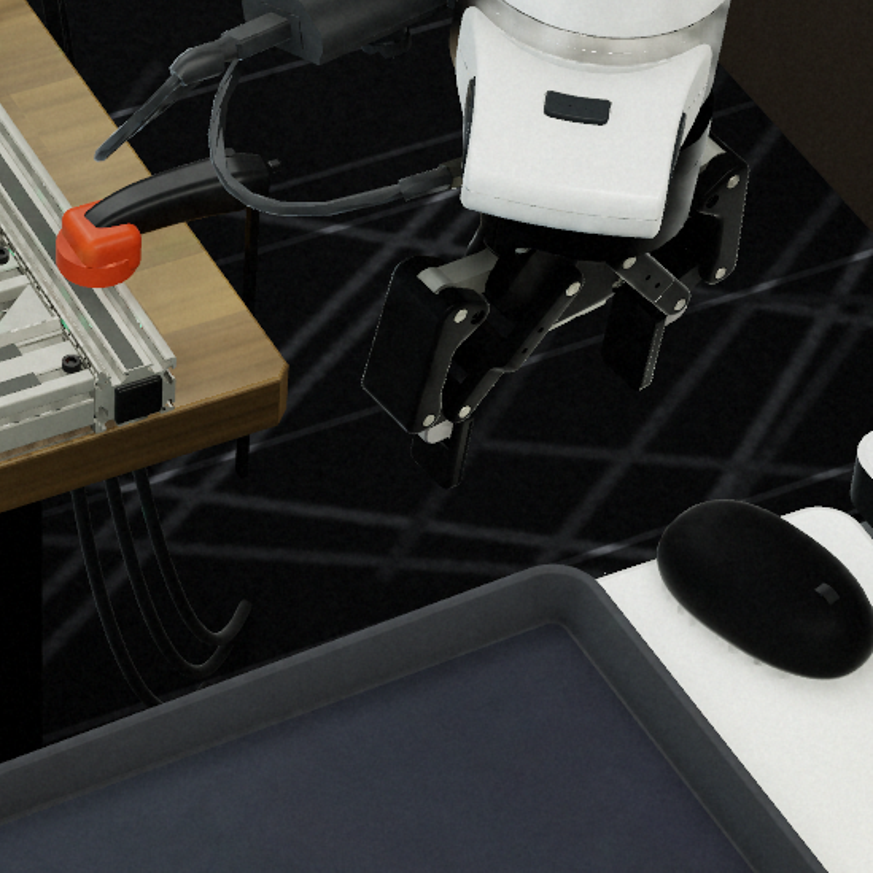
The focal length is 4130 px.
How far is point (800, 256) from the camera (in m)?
2.997
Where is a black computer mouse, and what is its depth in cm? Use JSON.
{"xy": [725, 570], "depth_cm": 164.9}
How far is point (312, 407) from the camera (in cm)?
285.9
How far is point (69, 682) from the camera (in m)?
2.657
